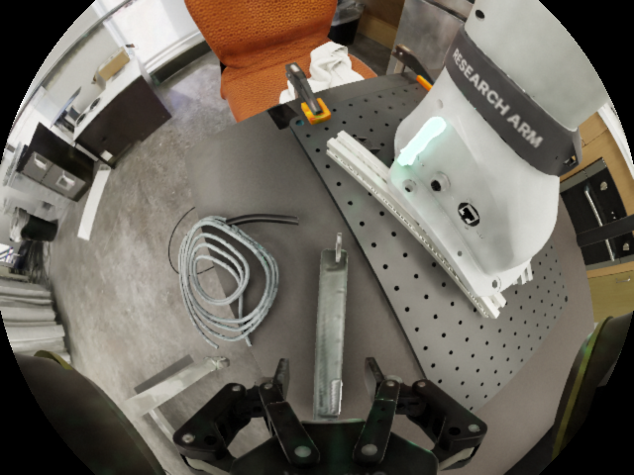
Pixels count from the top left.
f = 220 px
> what's the real distance the white panel @ x=89, y=220 to the grey-green bar @ x=338, y=288
Best guess: 192 centimetres.
> Estimate depth: the white panel @ x=89, y=220.
Around 105 centimetres.
> Is the spot at pixel x=474, y=104 at less than 4 centimetres from the camera? True or false?
False
